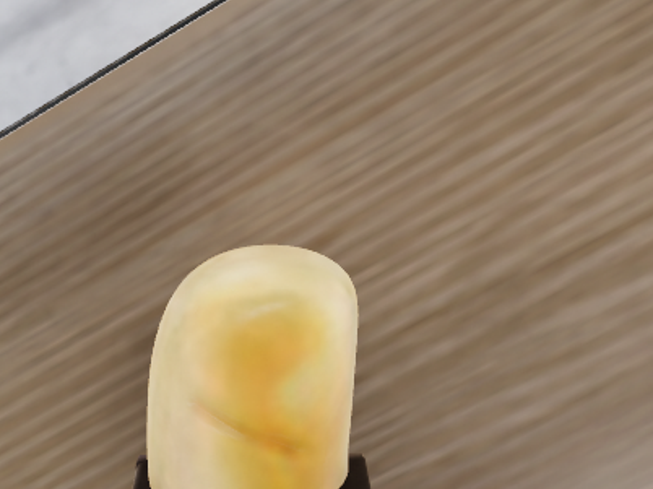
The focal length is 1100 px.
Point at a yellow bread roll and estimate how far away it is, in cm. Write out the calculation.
Pixel: (247, 462)
Opposite edges: (147, 406), (352, 406)
Size in the image = 352 − 147 = 205 px
True size ≈ 3.1 cm
Distance = focal length × true size ÷ size in the image = 1100 × 3.1 ÷ 205 = 16.6 cm
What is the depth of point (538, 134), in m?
0.22
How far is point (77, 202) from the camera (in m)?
0.22
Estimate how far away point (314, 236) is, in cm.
22.2
